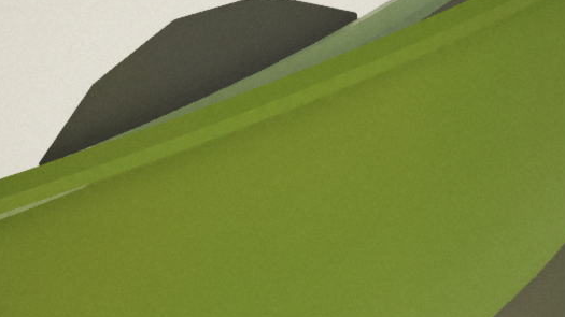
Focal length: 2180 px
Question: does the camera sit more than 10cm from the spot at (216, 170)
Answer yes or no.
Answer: Yes.

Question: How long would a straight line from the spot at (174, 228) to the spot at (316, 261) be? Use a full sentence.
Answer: Measured point to point, the spot at (174, 228) and the spot at (316, 261) are 1.7cm apart.

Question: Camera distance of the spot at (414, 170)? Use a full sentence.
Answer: Relative to the camera, the spot at (414, 170) sits at a depth of 22.5cm.

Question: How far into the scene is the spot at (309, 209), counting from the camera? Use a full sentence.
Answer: The depth of the spot at (309, 209) is 21.9cm.

